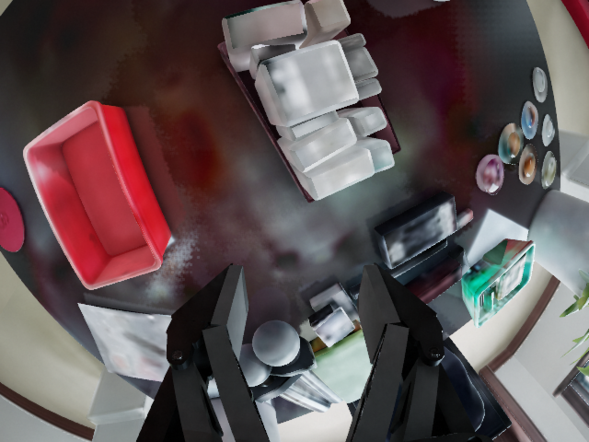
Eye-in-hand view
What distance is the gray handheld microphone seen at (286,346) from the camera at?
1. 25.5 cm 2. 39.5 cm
1
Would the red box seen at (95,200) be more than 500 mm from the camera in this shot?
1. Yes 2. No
2
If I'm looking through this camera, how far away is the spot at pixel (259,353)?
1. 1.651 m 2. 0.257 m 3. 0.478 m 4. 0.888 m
2
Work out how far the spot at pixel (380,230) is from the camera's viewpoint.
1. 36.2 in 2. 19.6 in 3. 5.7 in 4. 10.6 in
4
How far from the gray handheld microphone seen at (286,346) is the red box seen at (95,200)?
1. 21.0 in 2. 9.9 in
2
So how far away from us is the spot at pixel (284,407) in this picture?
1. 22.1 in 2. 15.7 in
2
